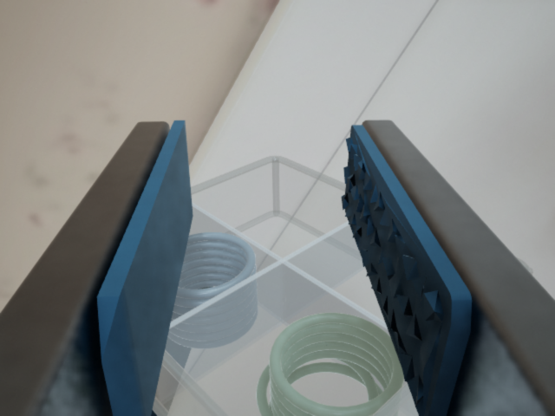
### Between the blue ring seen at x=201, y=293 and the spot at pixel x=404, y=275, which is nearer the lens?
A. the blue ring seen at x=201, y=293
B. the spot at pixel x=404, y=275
B. the spot at pixel x=404, y=275

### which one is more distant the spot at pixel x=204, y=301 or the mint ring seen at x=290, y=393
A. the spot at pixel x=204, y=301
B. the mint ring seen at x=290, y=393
A. the spot at pixel x=204, y=301

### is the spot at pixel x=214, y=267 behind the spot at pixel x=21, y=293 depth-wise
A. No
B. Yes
B. Yes

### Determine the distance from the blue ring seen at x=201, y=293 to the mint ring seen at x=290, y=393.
2.7 centimetres

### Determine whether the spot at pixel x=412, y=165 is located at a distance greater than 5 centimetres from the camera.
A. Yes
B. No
A. Yes

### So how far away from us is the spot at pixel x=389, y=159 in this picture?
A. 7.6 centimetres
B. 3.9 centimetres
A. 7.6 centimetres

